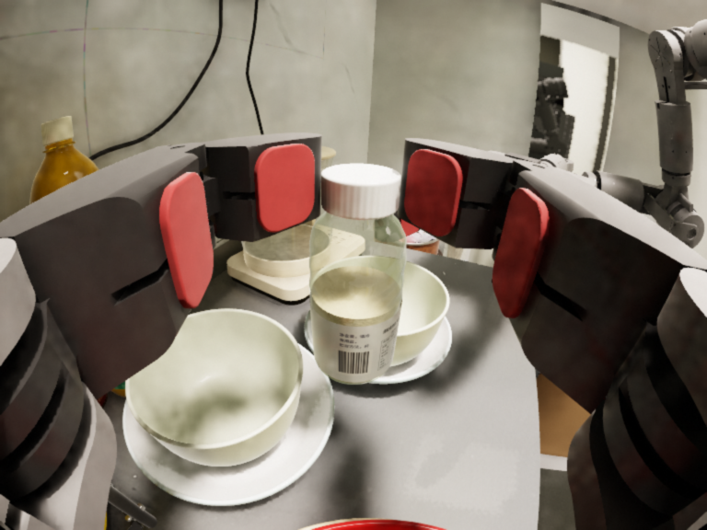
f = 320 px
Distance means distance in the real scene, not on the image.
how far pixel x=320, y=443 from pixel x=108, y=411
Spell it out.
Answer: twenty-four centimetres
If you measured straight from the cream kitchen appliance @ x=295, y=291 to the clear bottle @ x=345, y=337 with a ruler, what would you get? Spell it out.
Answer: twenty-seven centimetres
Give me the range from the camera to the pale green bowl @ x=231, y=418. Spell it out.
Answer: twenty-five centimetres
